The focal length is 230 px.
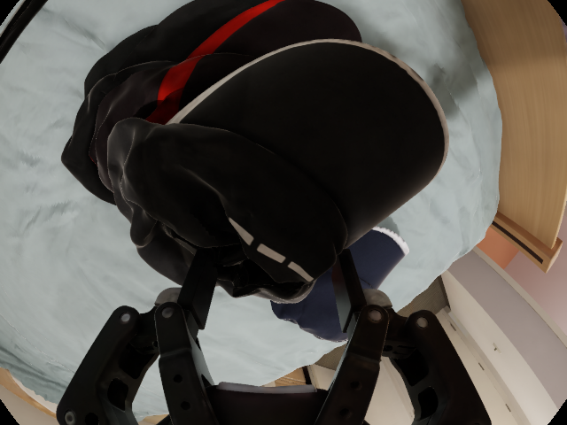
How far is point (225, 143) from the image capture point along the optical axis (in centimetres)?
8.0

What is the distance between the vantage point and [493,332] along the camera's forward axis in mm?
1010

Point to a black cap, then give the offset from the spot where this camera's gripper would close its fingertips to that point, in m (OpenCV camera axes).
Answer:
(261, 204), offset (-0.002, -0.027, -0.043)

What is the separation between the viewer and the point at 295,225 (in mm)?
87

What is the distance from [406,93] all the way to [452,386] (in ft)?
0.368

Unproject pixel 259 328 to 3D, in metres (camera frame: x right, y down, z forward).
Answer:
(-0.046, 0.217, 0.401)

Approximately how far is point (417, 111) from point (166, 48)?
0.681 feet

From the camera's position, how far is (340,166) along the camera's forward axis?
83 millimetres

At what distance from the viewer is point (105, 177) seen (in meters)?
0.175

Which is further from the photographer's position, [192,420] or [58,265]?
[58,265]

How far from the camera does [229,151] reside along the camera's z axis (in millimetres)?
80

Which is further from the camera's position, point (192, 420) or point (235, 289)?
point (235, 289)

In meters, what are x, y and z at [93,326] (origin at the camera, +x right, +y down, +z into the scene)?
(-0.412, 0.247, 0.345)

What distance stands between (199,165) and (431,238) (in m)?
0.419

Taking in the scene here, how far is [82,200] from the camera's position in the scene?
0.247m

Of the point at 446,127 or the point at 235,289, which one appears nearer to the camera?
the point at 446,127

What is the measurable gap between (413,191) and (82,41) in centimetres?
36.5

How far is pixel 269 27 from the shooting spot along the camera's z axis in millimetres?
141
